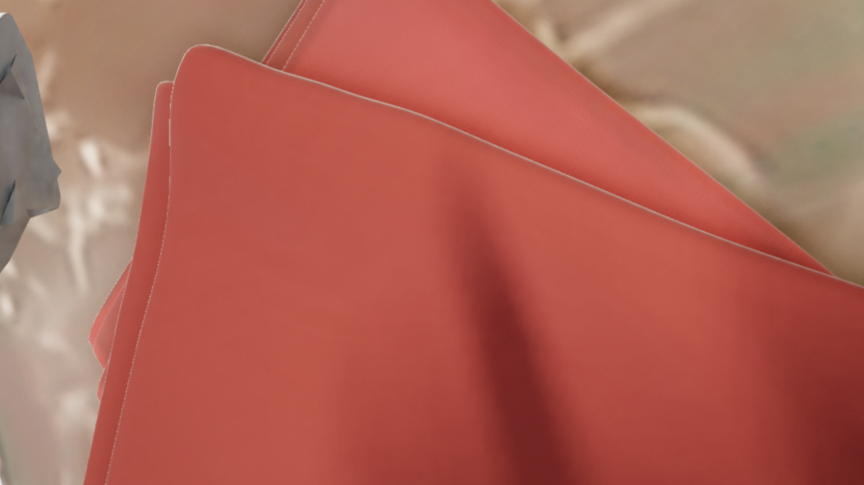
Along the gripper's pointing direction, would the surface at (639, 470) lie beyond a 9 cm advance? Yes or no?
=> No
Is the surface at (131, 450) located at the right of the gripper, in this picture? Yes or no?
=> No
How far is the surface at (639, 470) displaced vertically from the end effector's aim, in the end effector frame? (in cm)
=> Down by 9.3 cm
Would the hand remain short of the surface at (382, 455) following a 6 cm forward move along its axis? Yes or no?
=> Yes
